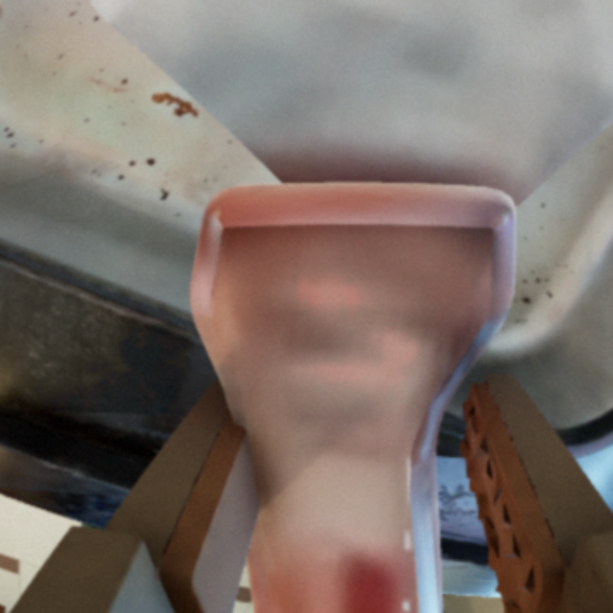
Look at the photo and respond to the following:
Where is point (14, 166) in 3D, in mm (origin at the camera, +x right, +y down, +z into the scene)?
(-196, -96, 280)

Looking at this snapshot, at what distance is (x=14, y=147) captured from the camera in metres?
0.294

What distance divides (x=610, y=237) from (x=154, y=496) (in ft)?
1.440

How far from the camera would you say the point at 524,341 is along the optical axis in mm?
406

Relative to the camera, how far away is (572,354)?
0.367 meters

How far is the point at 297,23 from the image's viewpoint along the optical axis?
0.164 feet

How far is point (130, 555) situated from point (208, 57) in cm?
5.1

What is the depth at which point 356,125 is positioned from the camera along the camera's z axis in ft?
0.170

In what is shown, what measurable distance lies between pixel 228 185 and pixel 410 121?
31.4cm

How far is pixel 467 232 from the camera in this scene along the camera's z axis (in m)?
0.045

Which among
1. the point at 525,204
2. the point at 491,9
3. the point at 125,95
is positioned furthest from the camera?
the point at 525,204

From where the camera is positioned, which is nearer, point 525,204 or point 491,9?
point 491,9

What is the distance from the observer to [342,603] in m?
0.063

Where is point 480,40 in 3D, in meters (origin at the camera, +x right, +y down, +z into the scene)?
(0.018, -0.031, 0.048)

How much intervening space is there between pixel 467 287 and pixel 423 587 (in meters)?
0.045

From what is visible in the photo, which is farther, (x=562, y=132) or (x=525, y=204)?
(x=525, y=204)

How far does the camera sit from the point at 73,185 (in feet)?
0.986

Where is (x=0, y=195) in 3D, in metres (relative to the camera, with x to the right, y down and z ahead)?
(-0.178, -0.067, 0.243)

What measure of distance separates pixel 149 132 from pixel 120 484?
9.23 inches

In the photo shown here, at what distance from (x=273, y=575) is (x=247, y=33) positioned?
2.77 inches

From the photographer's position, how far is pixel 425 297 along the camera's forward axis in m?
0.047

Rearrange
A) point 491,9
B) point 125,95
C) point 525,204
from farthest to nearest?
point 525,204 > point 125,95 > point 491,9
